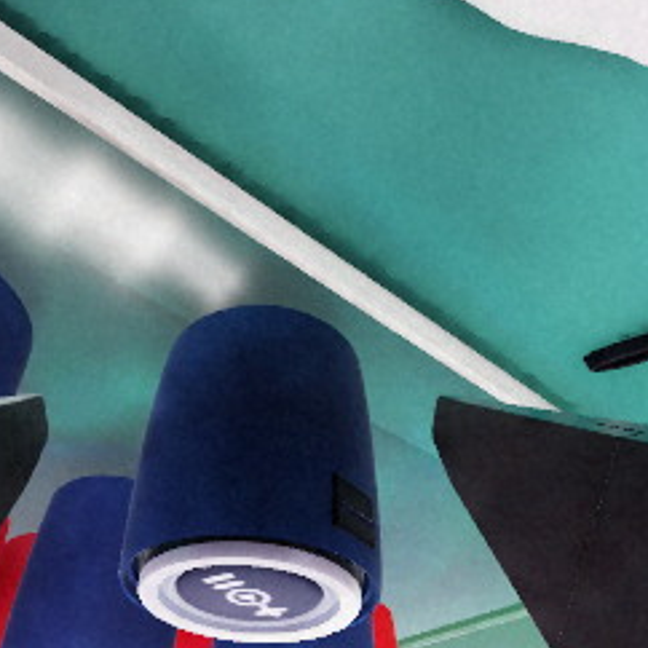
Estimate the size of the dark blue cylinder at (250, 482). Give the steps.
Actual span ≈ 12.1 cm
Edge pixels: (250, 305), (250, 642)
Apparent span = 642 - 305 = 337 px
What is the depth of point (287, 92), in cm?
18.9
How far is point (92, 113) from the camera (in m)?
0.162
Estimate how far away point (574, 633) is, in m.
0.081
